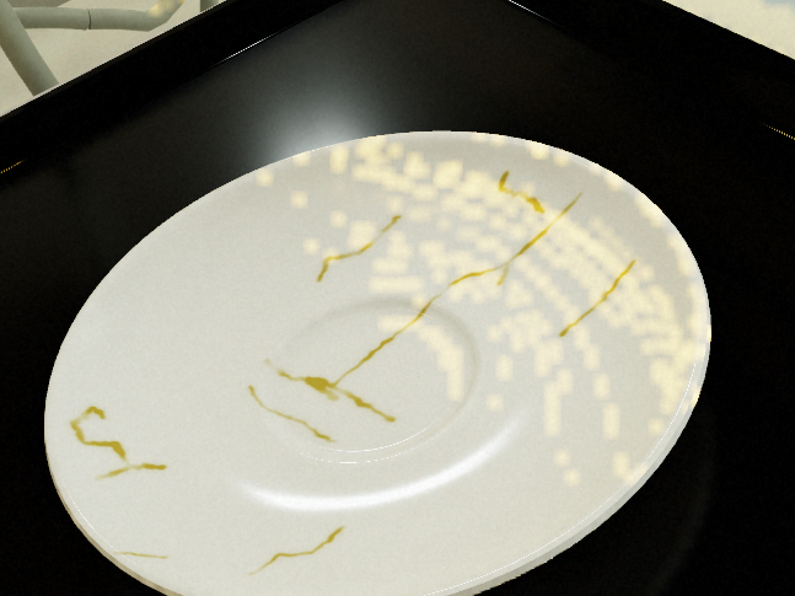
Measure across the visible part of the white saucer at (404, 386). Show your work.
Physical size: about 15.3 cm
Edges: (50, 471), (703, 284)
Size in the image = sqrt((703 - 50)^2 + (471 - 284)^2) = 679 px
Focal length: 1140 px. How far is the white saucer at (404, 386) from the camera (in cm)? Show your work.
Distance from the camera = focal length * physical size / size in the image = 1140 * 15.3 / 679 = 25.7 cm
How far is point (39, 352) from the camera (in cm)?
32.7
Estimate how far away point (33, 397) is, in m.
0.314
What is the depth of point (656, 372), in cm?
24.0
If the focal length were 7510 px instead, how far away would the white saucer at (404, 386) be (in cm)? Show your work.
Distance from the camera = focal length * physical size / size in the image = 7510 * 15.3 / 679 = 169.2 cm
